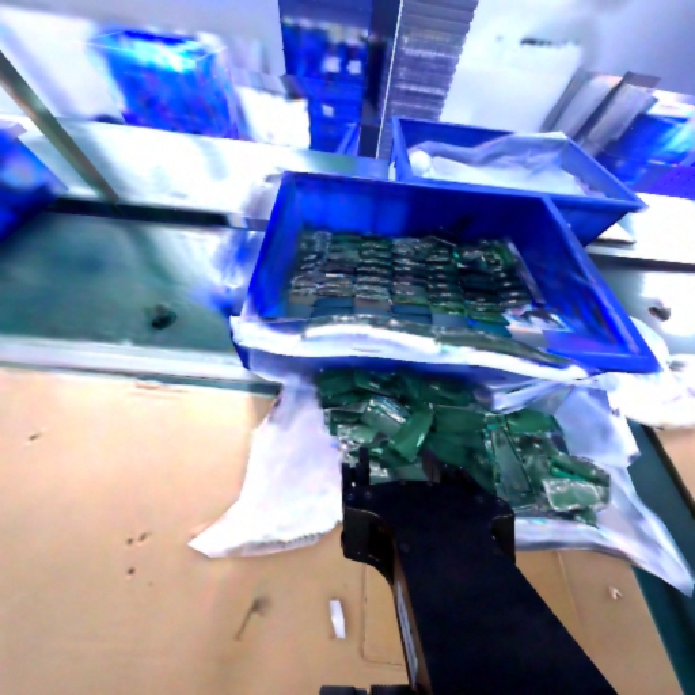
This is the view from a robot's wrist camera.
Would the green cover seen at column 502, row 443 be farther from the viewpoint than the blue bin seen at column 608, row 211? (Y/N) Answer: N
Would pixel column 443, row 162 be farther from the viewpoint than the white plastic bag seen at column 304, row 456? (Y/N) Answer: Y
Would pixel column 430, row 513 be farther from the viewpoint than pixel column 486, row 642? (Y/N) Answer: Y
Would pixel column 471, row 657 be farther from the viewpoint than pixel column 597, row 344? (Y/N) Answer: N
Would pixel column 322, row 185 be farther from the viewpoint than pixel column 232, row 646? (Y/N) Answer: Y
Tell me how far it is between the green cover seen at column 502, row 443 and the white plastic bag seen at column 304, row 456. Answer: The distance is about 288 millimetres.
